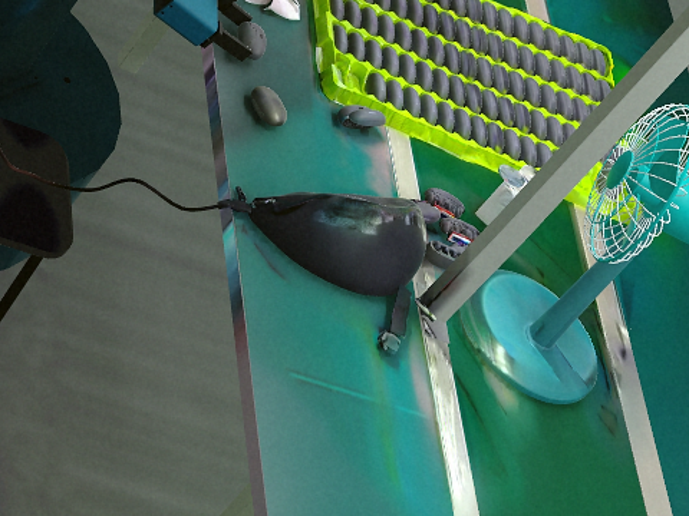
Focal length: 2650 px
<question>Let me know the depth of the chair at (10,217).</question>
<answer>12.8 ft</answer>
<question>Depth estimate for the green tray at (350,75), please.</question>
<answer>13.2 ft</answer>
<question>Estimate the camera's range to the black bag at (361,255).</question>
<answer>12.0 ft</answer>
<question>Where along the depth axis is the grey earbud case at (260,99), counting from the camera?</question>
<answer>12.5 ft</answer>
